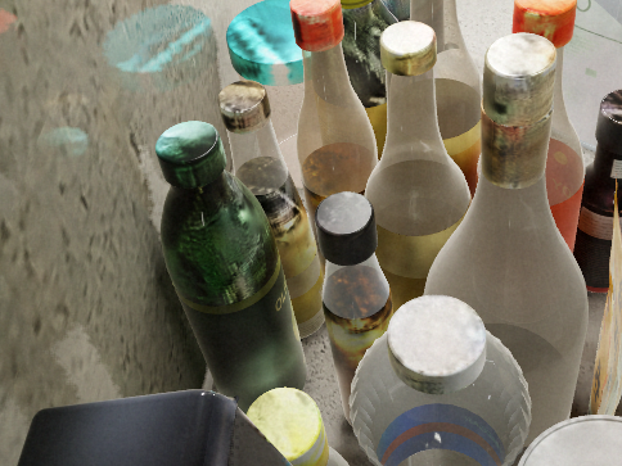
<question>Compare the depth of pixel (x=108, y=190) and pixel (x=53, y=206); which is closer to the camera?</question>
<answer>Looks like pixel (x=53, y=206).</answer>
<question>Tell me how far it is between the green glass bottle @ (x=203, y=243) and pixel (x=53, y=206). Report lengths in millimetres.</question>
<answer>About 106 millimeters.</answer>
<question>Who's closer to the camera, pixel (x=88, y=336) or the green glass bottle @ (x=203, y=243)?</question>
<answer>It's pixel (x=88, y=336).</answer>
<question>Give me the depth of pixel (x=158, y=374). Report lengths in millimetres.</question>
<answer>I'd say 474 millimeters.</answer>
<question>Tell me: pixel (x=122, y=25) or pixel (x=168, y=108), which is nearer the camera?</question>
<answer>That would be pixel (x=122, y=25).</answer>
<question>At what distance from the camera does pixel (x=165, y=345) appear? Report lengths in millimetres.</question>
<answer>Looks like 486 millimeters.</answer>
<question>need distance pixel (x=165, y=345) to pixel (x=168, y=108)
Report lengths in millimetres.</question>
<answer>approx 143 millimeters</answer>
